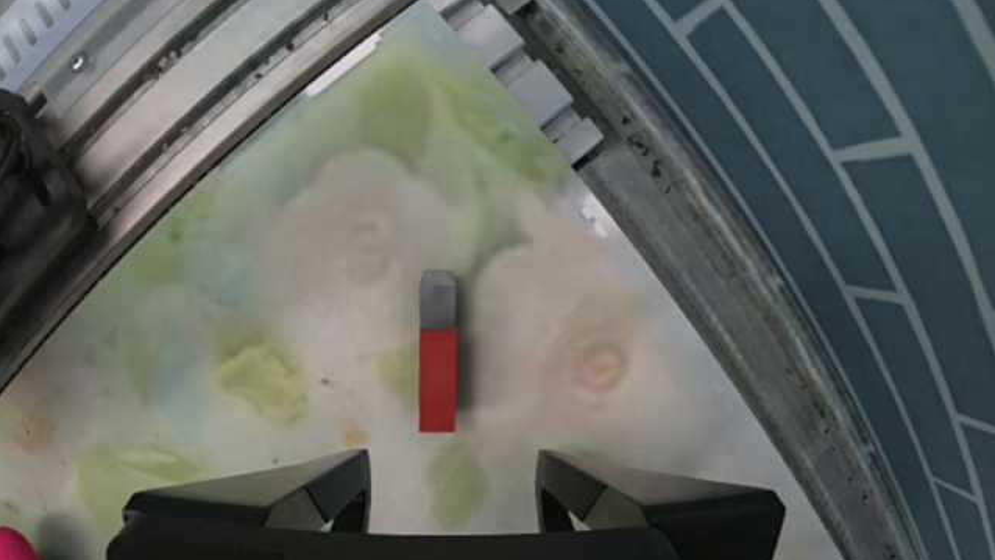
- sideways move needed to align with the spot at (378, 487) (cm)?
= left 2.7
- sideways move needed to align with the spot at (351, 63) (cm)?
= left 3.6
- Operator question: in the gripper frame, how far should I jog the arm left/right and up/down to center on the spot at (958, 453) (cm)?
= right 22.3, down 3.4
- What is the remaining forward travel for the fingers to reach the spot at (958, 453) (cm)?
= 3.4
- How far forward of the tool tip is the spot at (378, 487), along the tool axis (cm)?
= 6.4
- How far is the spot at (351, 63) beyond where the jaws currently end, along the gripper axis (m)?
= 0.081
